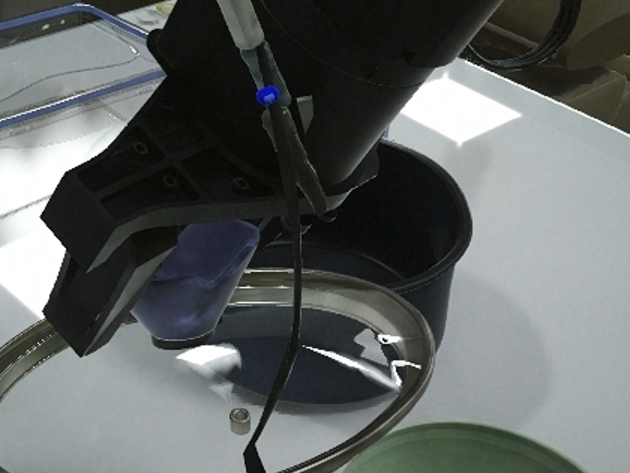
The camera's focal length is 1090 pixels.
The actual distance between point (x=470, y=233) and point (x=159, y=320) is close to 270 mm.
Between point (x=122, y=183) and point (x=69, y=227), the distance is 17 mm.
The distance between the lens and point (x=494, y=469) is 513 mm.
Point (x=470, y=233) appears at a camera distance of 583 mm.
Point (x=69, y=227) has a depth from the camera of 266 mm.
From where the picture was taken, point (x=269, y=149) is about 292 mm away.
